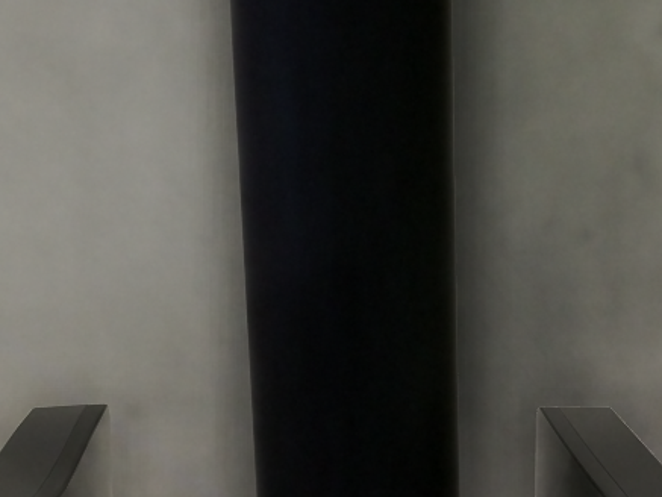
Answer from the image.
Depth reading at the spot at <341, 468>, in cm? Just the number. 12.4
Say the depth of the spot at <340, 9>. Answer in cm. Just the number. 11.9
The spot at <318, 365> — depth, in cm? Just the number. 12.3
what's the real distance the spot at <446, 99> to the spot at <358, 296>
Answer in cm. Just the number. 2.2
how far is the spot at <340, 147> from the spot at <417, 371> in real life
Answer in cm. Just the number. 2.4
